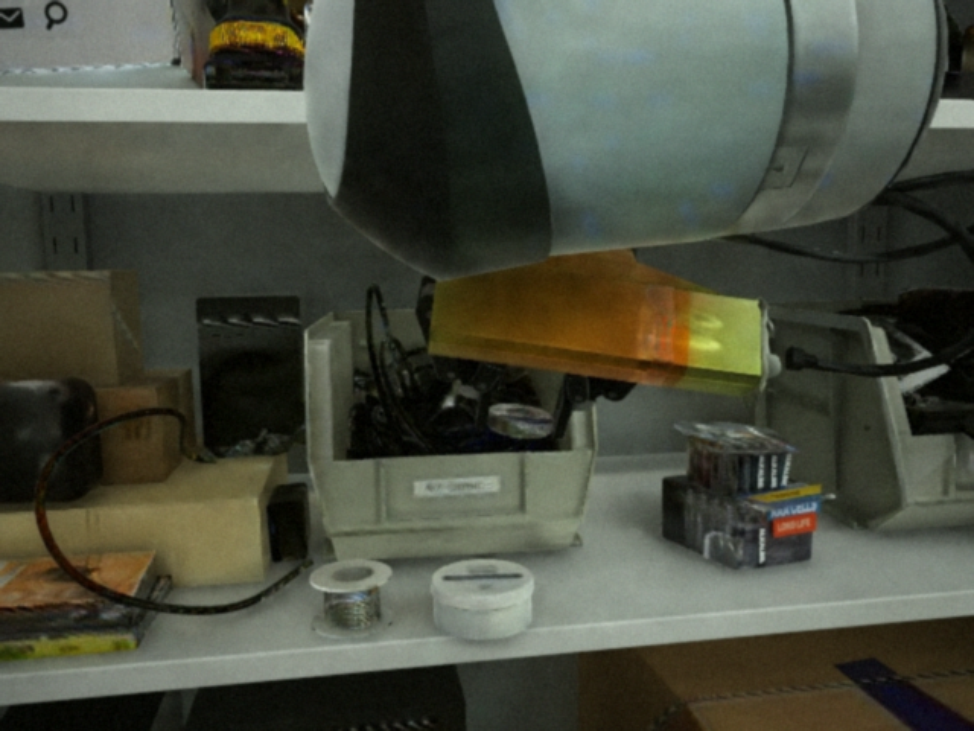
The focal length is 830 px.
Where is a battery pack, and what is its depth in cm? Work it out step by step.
Pixel: (740, 474)
Edges: (662, 479), (816, 513)
Apparent size = sqrt((816 - 662)^2 + (513 - 479)^2) = 158 px
Actual size ≈ 11.6 cm
Distance from the camera = focal length * actual size / apparent size = 830 * 11.6 / 158 = 60.9 cm
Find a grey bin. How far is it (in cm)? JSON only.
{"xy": [454, 521], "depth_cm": 59.0}
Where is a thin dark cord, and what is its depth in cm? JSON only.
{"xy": [63, 561], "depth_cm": 47.5}
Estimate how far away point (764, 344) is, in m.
0.335
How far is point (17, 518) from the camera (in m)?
0.563
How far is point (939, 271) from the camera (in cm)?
87.7
